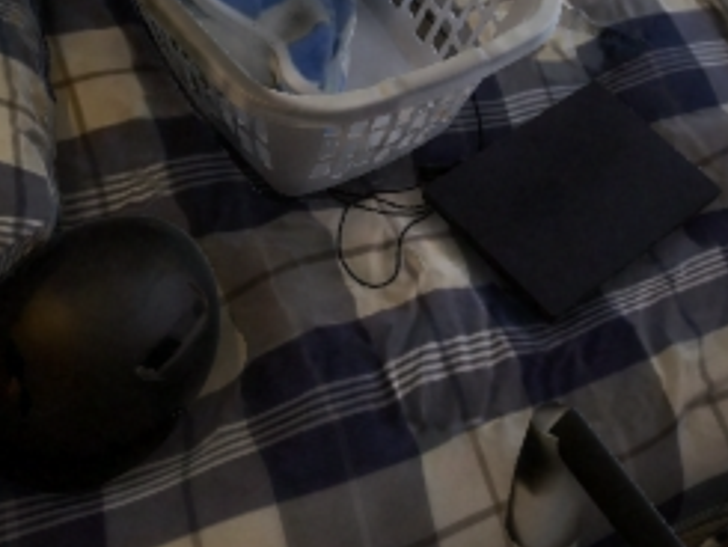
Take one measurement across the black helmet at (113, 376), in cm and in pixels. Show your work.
Physical span ≈ 20.7 cm
Edges: (15, 273), (169, 434)
Span in pixels = √((169 − 15)² + (434 − 273)²) = 223 px
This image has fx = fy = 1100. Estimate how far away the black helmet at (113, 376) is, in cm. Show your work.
Distance = focal length × physical span ÷ span in pixels = 1100 × 20.7 ÷ 223 = 102.1 cm
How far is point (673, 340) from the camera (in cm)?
124.0
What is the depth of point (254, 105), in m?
1.056
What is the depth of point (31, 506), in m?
1.004
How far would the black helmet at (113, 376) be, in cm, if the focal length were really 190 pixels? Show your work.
Distance = focal length × physical span ÷ span in pixels = 190 × 20.7 ÷ 223 = 17.6 cm
